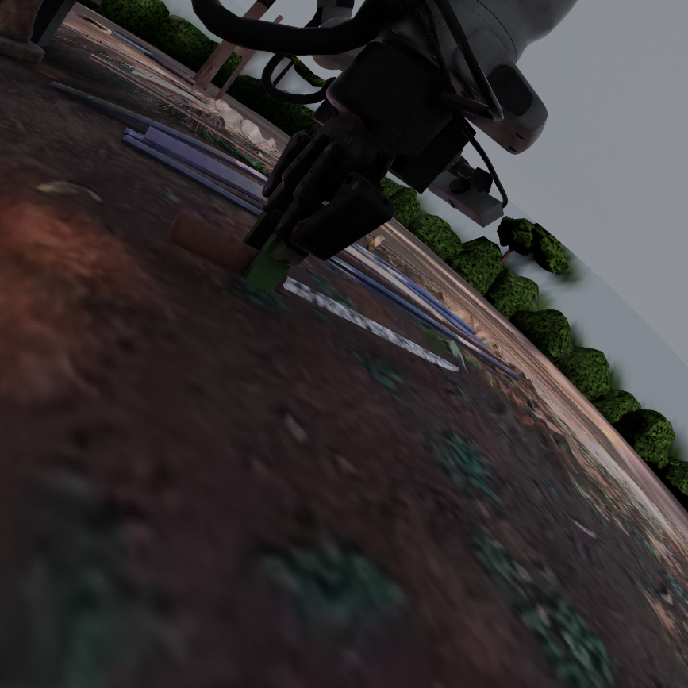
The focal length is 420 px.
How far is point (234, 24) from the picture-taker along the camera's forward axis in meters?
0.215

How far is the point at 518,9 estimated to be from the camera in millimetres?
178

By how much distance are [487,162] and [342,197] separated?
0.334 ft

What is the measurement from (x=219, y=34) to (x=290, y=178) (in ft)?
0.396

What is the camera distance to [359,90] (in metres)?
0.208

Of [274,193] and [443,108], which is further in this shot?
[274,193]

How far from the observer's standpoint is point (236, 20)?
0.214 meters

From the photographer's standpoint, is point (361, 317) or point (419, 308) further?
point (419, 308)

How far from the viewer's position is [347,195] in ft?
0.693

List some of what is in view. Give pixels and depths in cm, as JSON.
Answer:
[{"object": "long flat strip", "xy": [150, 137], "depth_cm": 42.6}]

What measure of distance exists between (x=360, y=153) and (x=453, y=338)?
55.4 centimetres

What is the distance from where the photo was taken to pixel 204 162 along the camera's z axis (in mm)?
476

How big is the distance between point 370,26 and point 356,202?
122mm

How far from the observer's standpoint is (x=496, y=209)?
27.5cm

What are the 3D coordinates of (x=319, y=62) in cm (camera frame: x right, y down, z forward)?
(-5.6, -55.9, 69.6)

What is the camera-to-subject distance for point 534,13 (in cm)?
18.1

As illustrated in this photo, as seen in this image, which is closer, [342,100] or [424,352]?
[342,100]

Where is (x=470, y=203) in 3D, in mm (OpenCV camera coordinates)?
(93, -103, 284)
